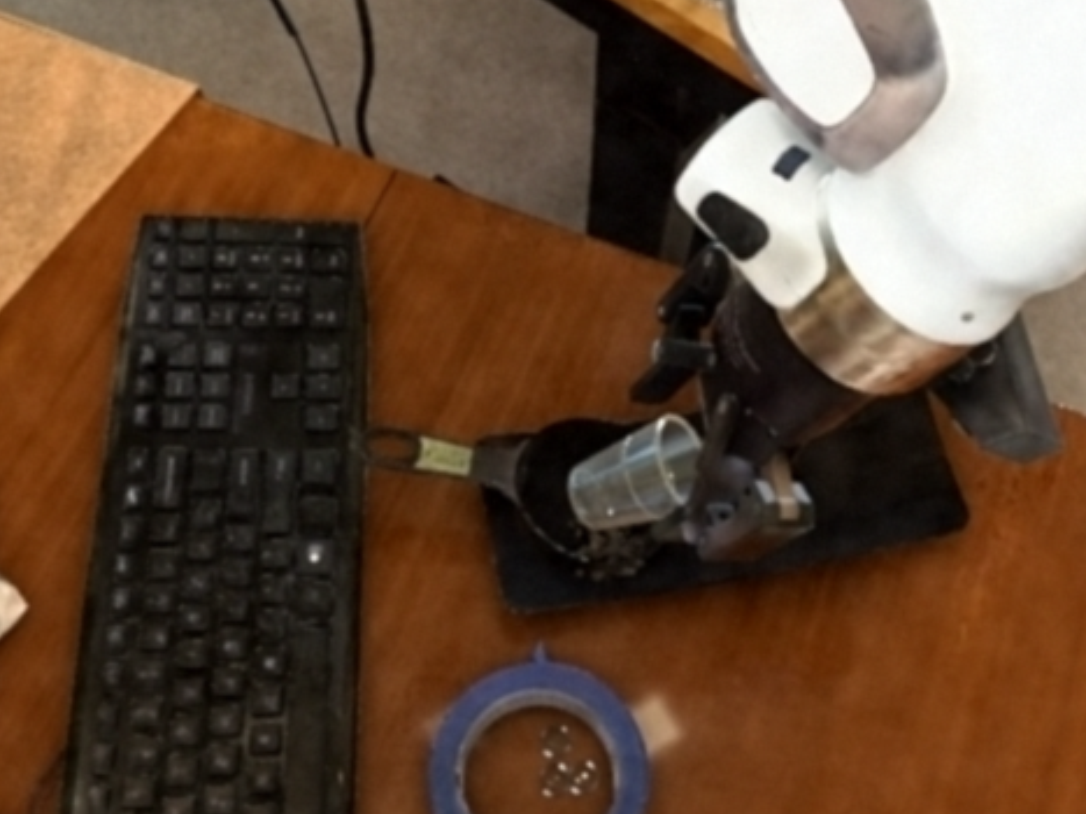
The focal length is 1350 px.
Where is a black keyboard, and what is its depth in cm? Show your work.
Pixel: (224, 480)
Opposite edges: (79, 635), (360, 651)
Apparent size = √((360 − 79)² + (651 − 635)²) = 281 px
Real size ≈ 13.9 cm
Distance from the camera = focal length × real size / apparent size = 1350 × 13.9 / 281 = 66.8 cm
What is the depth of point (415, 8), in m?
1.88
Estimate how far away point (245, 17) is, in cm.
185.4
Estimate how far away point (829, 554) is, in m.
0.73
